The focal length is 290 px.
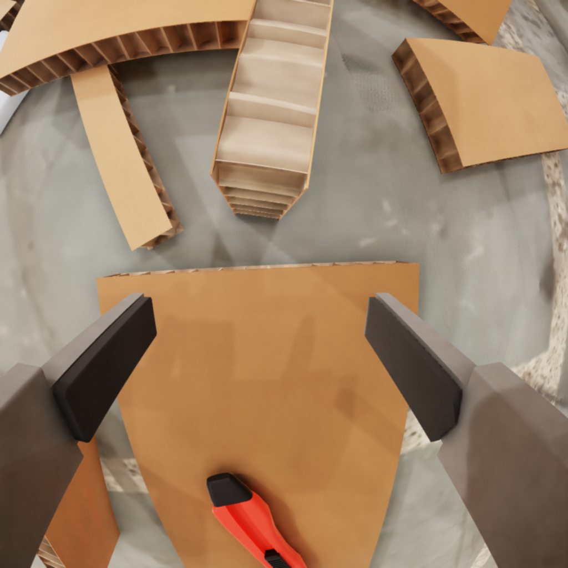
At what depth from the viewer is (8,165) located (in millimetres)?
142

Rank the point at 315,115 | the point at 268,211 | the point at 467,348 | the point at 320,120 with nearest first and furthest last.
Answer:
the point at 315,115
the point at 268,211
the point at 320,120
the point at 467,348

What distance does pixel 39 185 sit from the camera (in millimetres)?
149

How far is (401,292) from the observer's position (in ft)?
0.509

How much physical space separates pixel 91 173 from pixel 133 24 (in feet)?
0.319

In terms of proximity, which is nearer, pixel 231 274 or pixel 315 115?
pixel 315 115

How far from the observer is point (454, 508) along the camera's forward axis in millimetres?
226

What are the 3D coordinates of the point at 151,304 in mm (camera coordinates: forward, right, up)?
(77, -38, -6)

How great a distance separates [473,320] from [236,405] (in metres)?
0.182

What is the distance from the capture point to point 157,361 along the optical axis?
146 millimetres

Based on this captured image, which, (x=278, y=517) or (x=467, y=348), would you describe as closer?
(x=278, y=517)

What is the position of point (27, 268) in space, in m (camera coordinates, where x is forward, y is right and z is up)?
(0.155, -0.185, 0.011)

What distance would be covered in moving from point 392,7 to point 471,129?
133 mm

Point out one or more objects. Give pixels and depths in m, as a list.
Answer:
- narrow brown cardboard offcut (147,219): 0.137 m
- red utility knife (259,523): 0.149 m
- brown cardboard block (265,143): 0.073 m

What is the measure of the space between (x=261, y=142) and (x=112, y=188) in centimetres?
10.6

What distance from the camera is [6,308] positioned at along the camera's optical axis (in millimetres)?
155

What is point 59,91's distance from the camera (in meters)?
0.140

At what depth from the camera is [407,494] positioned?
211mm
